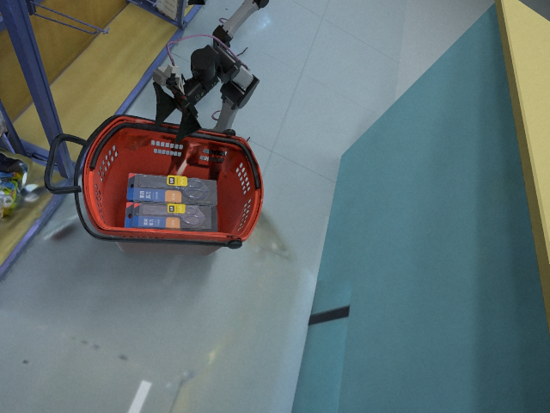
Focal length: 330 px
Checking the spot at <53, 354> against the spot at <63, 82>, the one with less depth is the spot at <53, 354>.
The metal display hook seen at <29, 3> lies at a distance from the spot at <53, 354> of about 1057 mm.
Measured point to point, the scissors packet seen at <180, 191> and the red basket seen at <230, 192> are 181 mm apart.
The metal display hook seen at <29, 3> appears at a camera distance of 1000 mm.
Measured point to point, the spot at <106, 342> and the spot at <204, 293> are 339 mm apart.
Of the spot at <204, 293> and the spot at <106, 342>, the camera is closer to the spot at <106, 342>.
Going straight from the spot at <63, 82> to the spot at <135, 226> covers 750 mm.
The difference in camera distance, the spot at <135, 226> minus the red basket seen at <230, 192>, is -192 mm.
